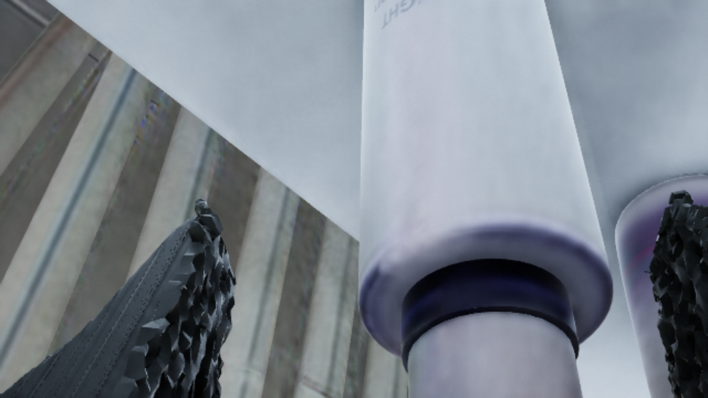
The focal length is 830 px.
Prompt: Left or right of the claw is the surface at (x=353, y=175)?
Response: left

Prompt: How far do the fingertips need to slide left or right to match up with the surface at (x=488, y=45)? Answer in m.
Response: 0.008 right

Prompt: Straight-line distance, gripper fingertips to the surface at (x=105, y=228)? Answer in m. Leave out the unit.
Response: 0.338

Prompt: Would the hand remain short of the surface at (x=353, y=175) following a 0.2 m forward move along its axis?
Response: No

